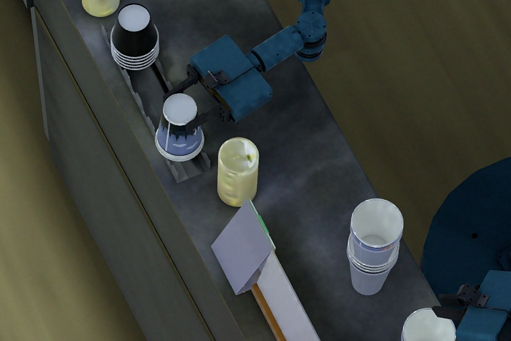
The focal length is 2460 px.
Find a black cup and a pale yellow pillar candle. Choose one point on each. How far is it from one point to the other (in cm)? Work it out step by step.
Black cup: pixel (133, 22), depth: about 455.5 cm
Pale yellow pillar candle: pixel (230, 173), depth: about 442.6 cm
Gap across the image: about 33.0 cm
Depth gap = 455.5 - 442.6 = 12.9 cm
Total distance = sqrt(gap across the image^2 + depth gap^2) = sqrt(33.0^2 + 12.9^2) = 35.4 cm
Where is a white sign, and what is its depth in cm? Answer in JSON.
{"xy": [287, 320], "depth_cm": 438.5}
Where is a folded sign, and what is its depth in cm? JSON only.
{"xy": [238, 249], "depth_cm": 444.9}
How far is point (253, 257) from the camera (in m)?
4.41
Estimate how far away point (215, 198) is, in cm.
456.1
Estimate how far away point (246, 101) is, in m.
4.45
